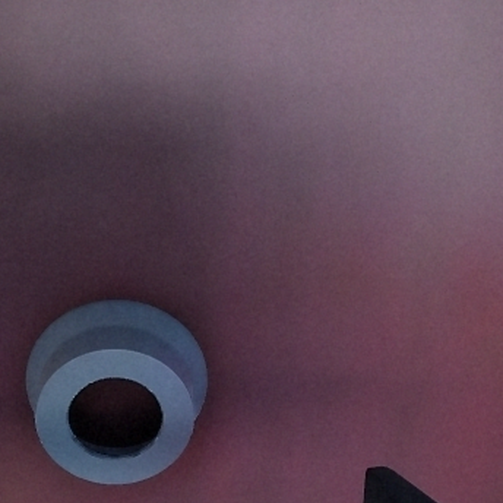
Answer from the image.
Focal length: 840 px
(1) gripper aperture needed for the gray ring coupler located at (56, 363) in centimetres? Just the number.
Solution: 4
